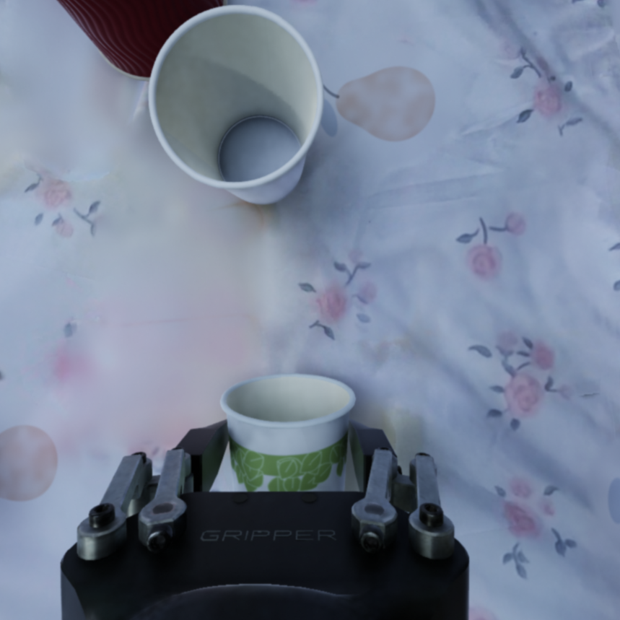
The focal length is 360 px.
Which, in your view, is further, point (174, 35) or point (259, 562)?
point (174, 35)

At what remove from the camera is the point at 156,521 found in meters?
0.086

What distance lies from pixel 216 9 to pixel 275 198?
0.287 ft

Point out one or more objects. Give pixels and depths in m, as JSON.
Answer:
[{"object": "white paper cup", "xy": [242, 65], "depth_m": 0.166}]

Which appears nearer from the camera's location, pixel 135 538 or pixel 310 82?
pixel 135 538

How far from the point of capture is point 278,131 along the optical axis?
212 mm

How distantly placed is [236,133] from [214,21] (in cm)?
7.3

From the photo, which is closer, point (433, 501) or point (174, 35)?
point (433, 501)

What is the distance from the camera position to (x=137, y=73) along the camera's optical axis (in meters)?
0.213

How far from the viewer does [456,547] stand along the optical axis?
0.286ft

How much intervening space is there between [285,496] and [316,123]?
0.431ft

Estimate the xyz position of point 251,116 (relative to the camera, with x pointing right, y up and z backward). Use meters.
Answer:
(-0.035, 0.115, -0.210)

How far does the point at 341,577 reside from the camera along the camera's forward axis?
0.257ft

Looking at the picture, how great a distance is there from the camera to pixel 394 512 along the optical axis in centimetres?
9.0

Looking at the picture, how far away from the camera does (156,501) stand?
3.70 inches

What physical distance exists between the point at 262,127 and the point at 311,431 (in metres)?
0.172

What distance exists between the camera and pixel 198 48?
14.7 cm

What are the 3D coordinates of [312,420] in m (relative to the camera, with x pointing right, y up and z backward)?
(0.001, -0.047, -0.156)
